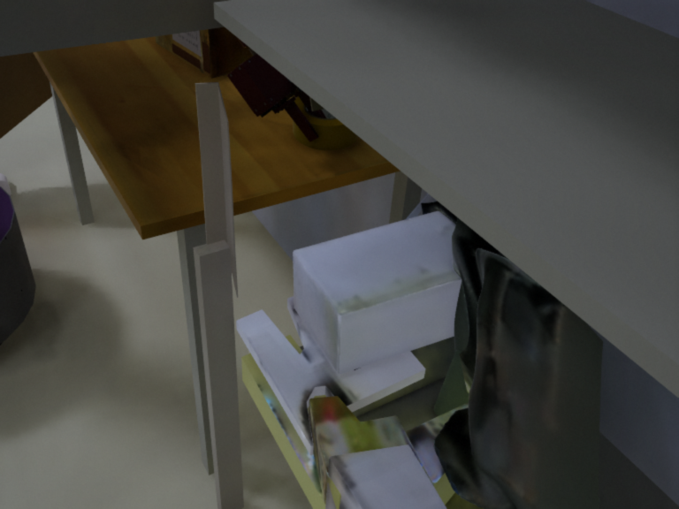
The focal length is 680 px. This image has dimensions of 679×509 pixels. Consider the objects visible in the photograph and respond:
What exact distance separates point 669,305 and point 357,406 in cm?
64.7

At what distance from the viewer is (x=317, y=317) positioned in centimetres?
104.5

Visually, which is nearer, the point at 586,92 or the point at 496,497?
the point at 586,92

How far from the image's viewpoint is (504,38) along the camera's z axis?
79.2cm

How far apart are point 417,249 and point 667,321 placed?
67.2 cm

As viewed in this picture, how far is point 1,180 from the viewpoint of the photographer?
7.595ft

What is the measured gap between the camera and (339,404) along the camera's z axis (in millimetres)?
977

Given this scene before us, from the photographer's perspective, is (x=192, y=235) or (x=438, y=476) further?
(x=192, y=235)

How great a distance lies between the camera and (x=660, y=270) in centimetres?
45.6

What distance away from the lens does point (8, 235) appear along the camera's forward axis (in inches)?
65.52

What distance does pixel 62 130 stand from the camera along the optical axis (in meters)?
2.014

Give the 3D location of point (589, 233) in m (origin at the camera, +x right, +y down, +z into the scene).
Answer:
(0.178, -0.015, 0.486)

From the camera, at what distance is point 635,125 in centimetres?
62.9

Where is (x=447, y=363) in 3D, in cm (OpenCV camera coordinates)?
(19.0, 19.1, 119.4)

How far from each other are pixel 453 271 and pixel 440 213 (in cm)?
15.9

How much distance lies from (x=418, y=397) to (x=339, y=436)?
27.7cm

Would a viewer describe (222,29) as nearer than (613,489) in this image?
No
